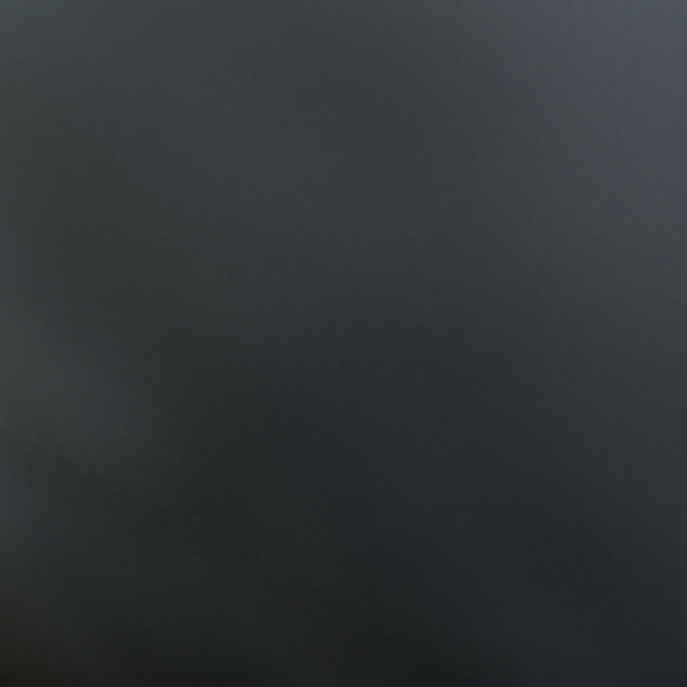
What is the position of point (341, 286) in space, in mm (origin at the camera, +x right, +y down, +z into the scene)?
(-1, -21, 800)

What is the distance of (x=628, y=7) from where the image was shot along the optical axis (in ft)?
2.058

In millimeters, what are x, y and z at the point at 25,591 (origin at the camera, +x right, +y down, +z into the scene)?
(-168, 131, 1153)

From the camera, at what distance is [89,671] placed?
1.182 m

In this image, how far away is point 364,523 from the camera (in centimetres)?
90.8

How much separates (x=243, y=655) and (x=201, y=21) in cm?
41.4

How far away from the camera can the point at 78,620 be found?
114.1 cm

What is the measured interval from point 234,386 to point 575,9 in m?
0.297

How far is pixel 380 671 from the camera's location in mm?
993

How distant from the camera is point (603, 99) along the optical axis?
25.93 inches

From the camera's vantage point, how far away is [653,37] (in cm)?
63.0

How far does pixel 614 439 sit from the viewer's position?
773mm

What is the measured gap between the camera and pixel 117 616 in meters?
1.110

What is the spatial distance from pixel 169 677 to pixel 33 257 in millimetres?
307

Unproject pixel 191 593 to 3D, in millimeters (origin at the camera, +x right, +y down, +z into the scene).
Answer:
(-73, 120, 1045)
